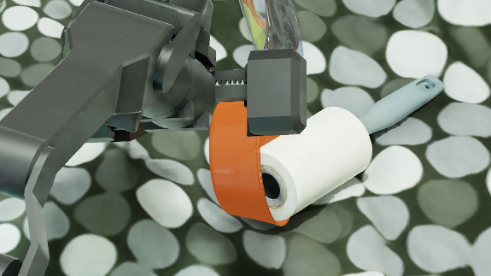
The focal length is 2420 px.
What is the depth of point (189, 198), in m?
1.98
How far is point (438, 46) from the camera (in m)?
2.15
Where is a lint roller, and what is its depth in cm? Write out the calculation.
Pixel: (332, 153)
Endpoints: (330, 106), (368, 166)
Size in pixels = √((368 - 330)² + (166 - 106)²) = 71 px
Real size ≈ 5.8 cm
Distance = focal length · real size / size in pixels = 2420 · 5.8 / 71 = 197.7 cm
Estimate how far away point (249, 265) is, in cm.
195.6
